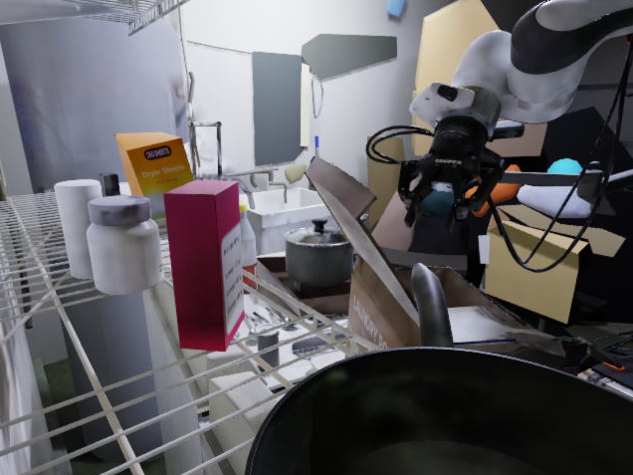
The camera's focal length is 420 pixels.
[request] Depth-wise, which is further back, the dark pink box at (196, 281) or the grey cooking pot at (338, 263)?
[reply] The grey cooking pot
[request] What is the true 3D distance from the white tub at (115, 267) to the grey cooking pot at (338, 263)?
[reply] Roughly 712 mm
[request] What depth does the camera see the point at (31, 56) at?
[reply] Roughly 1245 mm
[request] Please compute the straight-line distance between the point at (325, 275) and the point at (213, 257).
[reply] Roughly 781 mm
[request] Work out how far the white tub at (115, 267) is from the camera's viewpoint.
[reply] Roughly 427 mm
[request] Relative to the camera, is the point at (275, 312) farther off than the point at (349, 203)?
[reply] Yes
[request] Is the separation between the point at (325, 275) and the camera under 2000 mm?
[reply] Yes
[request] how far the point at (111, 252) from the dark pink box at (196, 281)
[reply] Roughly 159 mm
